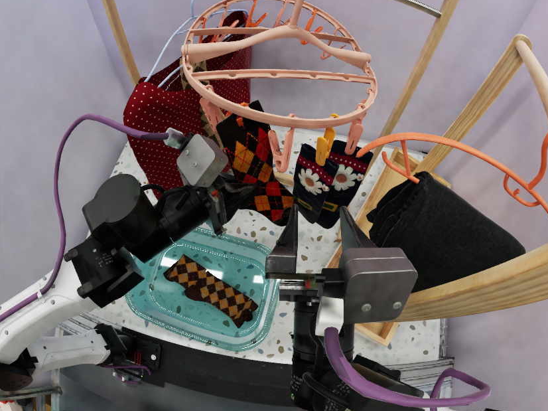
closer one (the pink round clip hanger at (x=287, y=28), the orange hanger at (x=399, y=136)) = The orange hanger.
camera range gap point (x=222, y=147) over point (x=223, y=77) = 182 mm.
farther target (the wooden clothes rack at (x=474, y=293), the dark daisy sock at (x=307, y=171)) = The dark daisy sock.
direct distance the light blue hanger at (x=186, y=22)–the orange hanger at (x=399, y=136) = 386 mm.
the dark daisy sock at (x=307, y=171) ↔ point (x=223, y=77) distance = 197 mm.
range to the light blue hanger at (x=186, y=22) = 330 mm.
